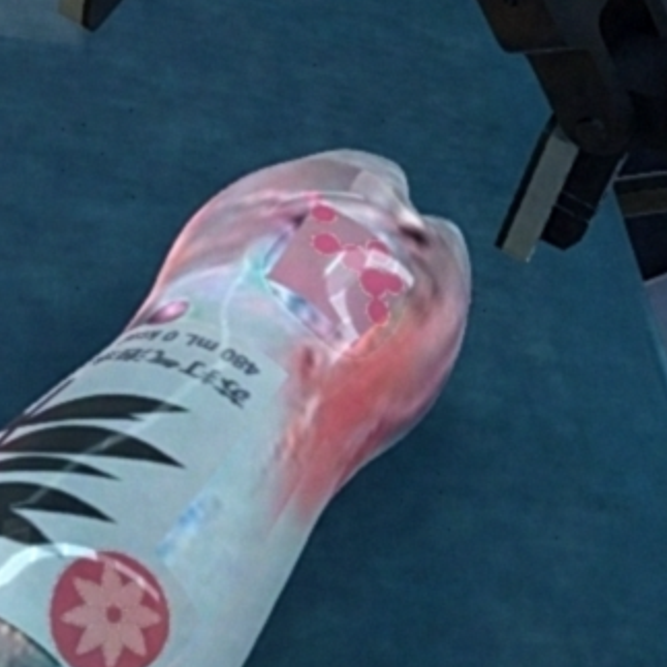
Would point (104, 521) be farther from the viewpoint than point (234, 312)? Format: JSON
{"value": false}

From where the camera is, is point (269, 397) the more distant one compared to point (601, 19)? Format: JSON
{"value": true}

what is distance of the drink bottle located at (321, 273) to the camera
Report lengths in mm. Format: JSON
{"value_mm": 429}

